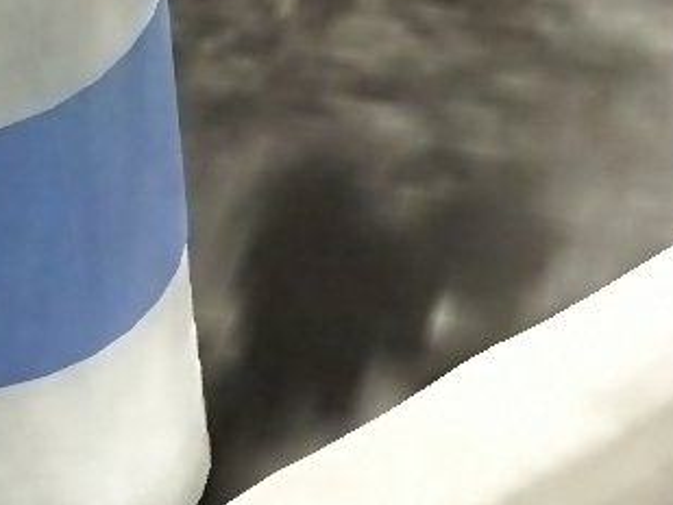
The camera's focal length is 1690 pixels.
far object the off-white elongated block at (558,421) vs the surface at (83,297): off-white elongated block at (558,421)
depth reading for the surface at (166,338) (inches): 10
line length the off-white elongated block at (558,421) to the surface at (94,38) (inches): 5
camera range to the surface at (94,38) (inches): 8
